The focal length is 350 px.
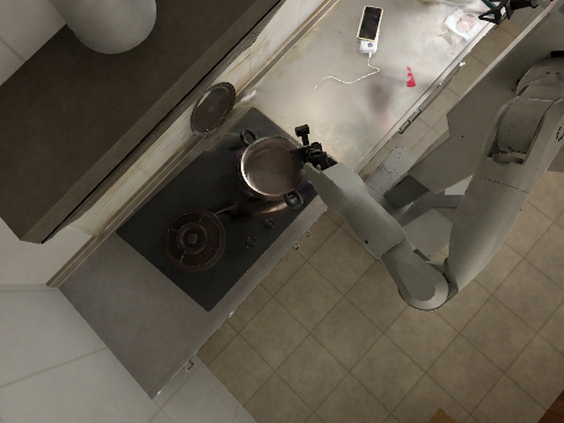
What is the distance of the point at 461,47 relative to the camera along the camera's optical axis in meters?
1.572

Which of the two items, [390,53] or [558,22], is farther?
[390,53]

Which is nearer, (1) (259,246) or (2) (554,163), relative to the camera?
(2) (554,163)

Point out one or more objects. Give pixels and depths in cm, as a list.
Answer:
- gas cooktop [213,195]: 138.2 cm
- round lid [223,102]: 137.9 cm
- steel cooking pot [268,160]: 136.1 cm
- smartphone [371,13]: 154.3 cm
- range hood [113,53]: 60.9 cm

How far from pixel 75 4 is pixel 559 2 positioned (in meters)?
0.905

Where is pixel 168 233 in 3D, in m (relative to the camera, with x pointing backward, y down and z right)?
(-1.333, 0.087, -0.453)

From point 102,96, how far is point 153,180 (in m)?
0.767

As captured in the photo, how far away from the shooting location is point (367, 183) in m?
2.023

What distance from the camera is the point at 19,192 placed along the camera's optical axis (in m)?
0.561

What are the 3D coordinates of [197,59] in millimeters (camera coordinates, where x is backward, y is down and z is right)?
(-620, -278, -155)

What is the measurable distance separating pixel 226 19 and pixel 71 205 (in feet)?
1.469

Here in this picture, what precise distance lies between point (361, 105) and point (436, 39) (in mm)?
452

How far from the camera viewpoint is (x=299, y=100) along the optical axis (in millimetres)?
1495

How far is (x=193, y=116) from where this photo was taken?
4.181 ft

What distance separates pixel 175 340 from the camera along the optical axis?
1265 mm

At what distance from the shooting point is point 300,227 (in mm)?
1376

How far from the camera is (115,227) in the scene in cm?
134.4

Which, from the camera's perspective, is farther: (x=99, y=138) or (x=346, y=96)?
(x=346, y=96)
